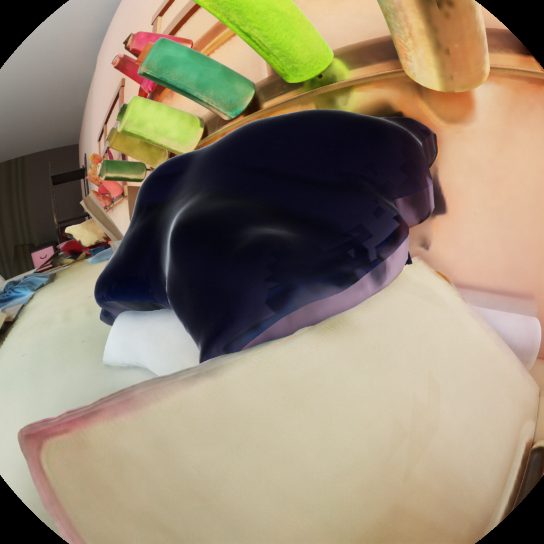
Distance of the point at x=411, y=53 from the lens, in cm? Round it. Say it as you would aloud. Eight centimetres.
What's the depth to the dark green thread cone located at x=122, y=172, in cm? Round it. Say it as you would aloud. Thirty-eight centimetres.
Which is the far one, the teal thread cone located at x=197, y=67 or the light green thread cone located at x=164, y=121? The light green thread cone.
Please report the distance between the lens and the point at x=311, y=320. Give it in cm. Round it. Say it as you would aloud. Eight centimetres.
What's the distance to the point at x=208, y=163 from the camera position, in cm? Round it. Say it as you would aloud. Fourteen centimetres.
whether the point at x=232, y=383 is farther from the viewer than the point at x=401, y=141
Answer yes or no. No.
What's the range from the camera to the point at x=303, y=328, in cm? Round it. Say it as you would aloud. Eight centimetres.
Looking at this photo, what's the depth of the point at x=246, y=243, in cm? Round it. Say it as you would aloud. Eight centimetres.
